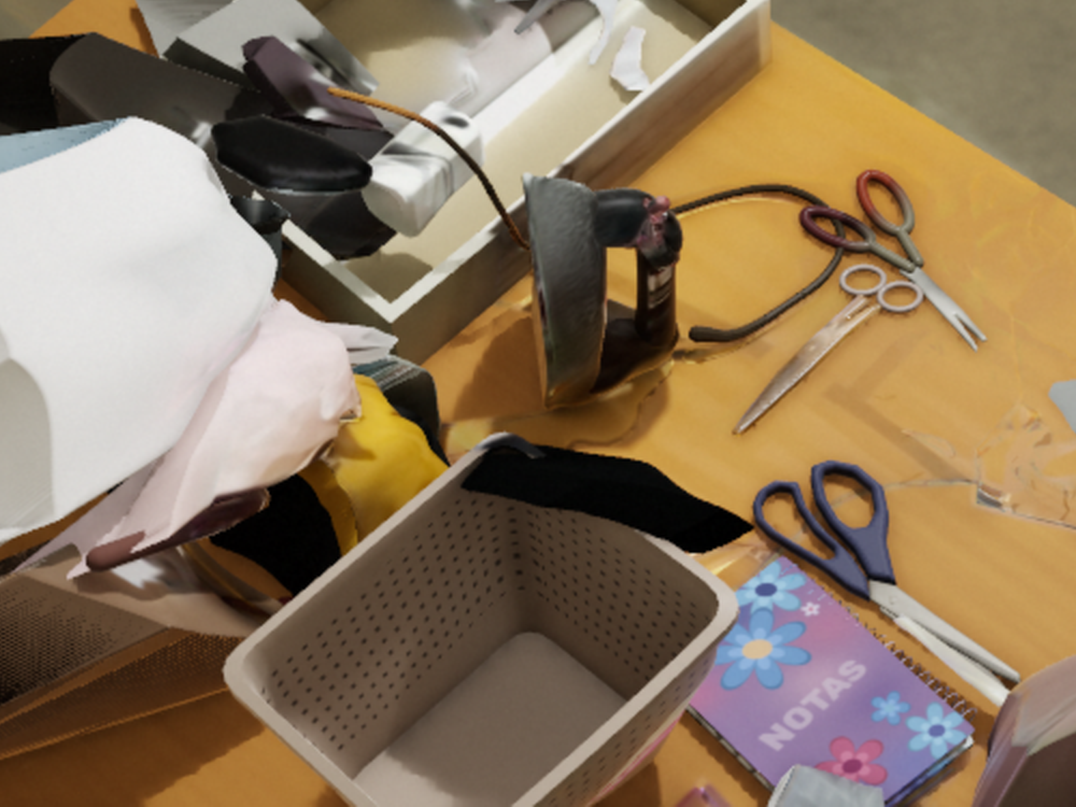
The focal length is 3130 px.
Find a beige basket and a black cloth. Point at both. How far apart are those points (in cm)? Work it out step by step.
Beige basket: pixel (448, 614), depth ≈ 227.1 cm
Black cloth: pixel (584, 478), depth ≈ 214.2 cm
Offset in the image plane ≈ 13.9 cm
Depth offset = 227.1 - 214.2 = 12.9 cm
Total distance = sqrt(offset in the image plane^2 + depth offset^2) = sqrt(13.9^2 + 12.9^2) = 19.0 cm
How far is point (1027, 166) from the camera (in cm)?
351.1
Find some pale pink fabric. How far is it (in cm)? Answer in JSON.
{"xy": [278, 366], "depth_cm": 225.6}
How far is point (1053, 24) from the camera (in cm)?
362.1
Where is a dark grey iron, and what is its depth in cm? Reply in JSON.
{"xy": [571, 334], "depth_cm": 236.5}
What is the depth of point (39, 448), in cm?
221.2
